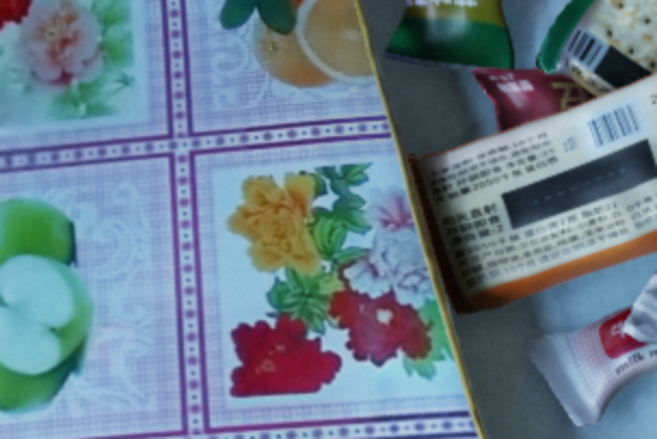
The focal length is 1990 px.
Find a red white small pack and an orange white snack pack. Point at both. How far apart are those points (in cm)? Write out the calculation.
Red white small pack: at (578, 370), depth ≈ 71.4 cm
Orange white snack pack: at (550, 206), depth ≈ 72.0 cm
Gap across the image ≈ 5.9 cm
Depth gap = 72.0 - 71.4 = 0.6 cm
Distance = √(gap across the image² + depth gap²) = √(5.9² + 0.6²) = 5.9 cm
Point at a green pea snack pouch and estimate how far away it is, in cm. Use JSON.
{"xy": [441, 7], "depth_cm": 79.1}
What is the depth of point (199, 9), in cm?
83.2
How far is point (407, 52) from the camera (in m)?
0.800
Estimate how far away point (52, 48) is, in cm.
83.5
